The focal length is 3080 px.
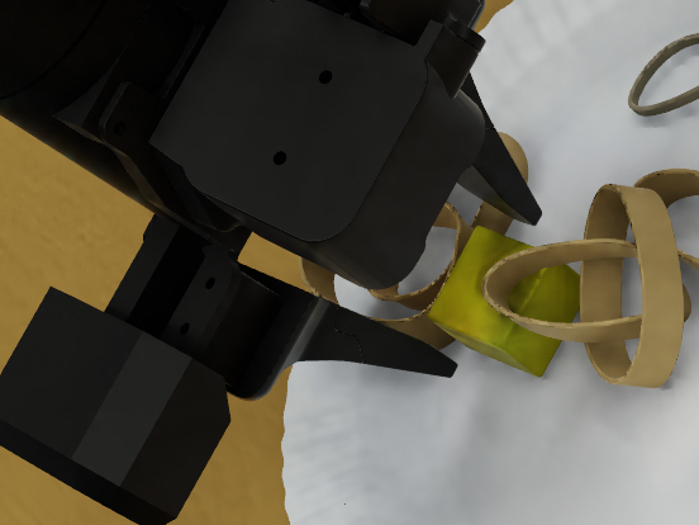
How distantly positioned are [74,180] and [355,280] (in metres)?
0.30

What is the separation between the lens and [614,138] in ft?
2.60

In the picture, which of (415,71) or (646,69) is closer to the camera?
(415,71)

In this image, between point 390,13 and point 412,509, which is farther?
point 412,509

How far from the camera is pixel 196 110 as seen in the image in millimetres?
671

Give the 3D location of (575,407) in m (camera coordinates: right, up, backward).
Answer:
(0.056, -0.036, -0.758)

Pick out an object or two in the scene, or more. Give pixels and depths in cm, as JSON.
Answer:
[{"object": "thin rubber band", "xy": [637, 85], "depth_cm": 79.0}]

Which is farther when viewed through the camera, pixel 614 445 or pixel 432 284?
pixel 432 284

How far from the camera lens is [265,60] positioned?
0.67 metres

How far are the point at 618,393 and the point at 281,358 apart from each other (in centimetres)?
9.0

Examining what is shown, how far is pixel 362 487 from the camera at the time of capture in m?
0.78

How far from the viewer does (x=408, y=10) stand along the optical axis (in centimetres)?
65.4

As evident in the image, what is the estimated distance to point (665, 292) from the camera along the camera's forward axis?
0.73 m

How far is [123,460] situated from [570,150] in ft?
0.56

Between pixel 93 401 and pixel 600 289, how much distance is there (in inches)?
5.39

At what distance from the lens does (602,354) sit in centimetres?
74.9

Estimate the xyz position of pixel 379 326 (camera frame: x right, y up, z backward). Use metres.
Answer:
(0.007, -0.016, -0.748)

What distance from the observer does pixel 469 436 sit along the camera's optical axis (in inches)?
30.66
